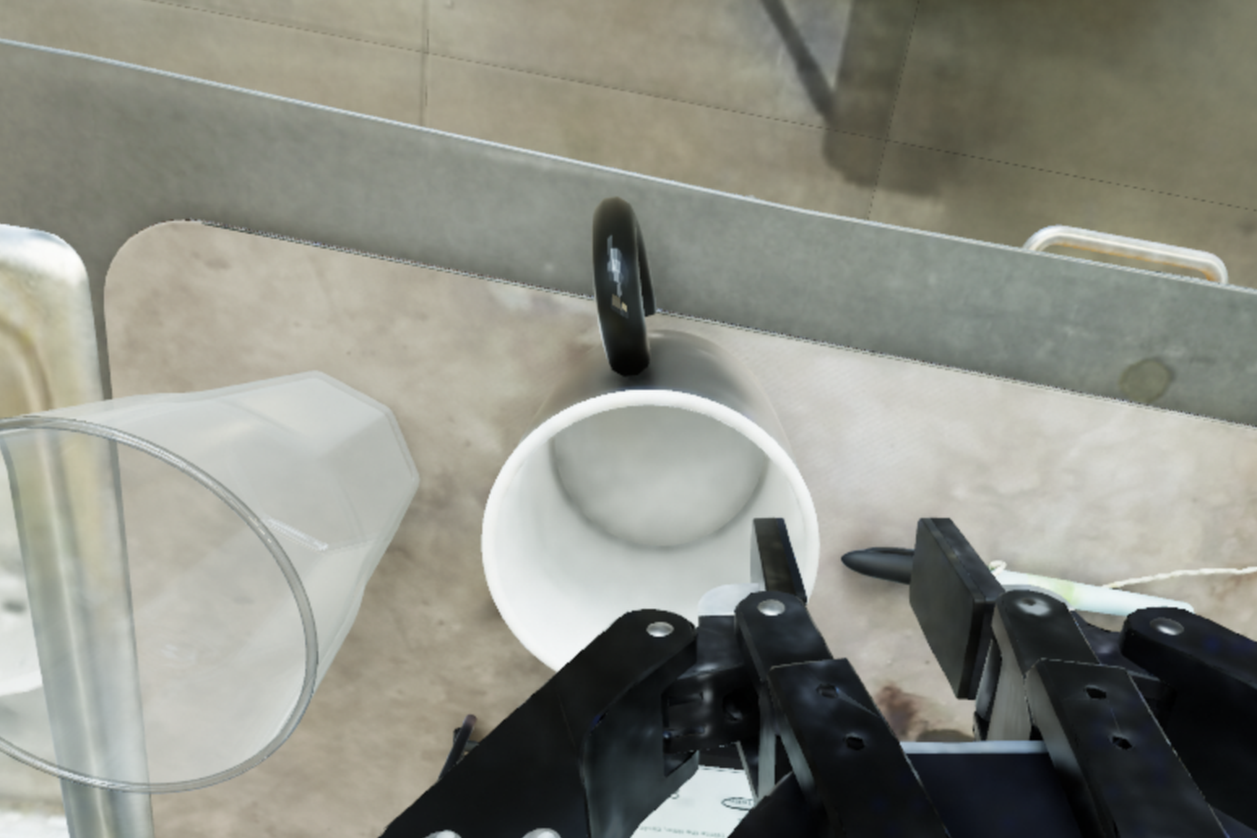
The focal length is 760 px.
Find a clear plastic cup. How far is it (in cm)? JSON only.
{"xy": [111, 661], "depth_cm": 20.9}
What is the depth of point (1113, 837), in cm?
7.5
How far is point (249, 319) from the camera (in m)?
0.256
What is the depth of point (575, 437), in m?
0.267
